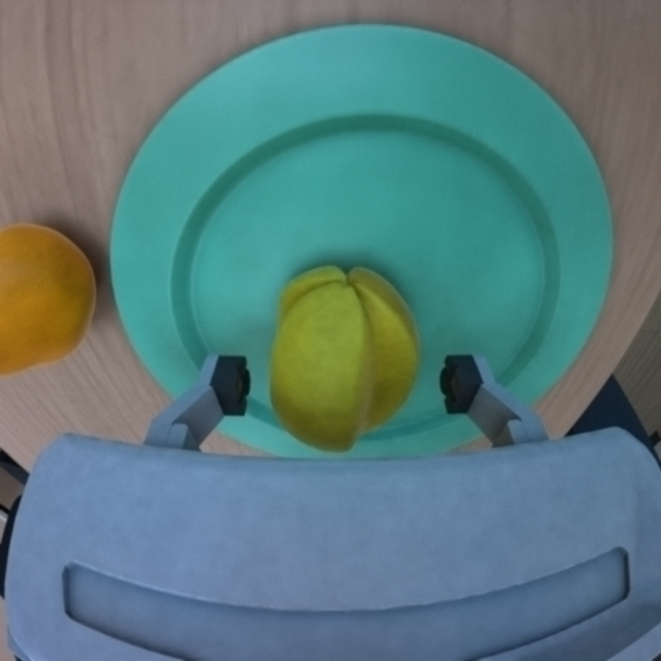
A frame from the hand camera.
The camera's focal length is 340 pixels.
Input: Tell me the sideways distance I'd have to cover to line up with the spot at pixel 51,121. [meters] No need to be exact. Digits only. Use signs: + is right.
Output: -0.13
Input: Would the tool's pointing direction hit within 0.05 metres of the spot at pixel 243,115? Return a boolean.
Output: False
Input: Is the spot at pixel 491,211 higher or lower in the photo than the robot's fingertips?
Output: Higher
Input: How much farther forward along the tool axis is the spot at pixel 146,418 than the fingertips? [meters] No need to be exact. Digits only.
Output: 0.04
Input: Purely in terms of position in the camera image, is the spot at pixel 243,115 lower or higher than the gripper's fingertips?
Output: Higher
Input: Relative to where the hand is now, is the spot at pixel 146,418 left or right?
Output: left
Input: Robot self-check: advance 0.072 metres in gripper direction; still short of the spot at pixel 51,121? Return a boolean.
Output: False
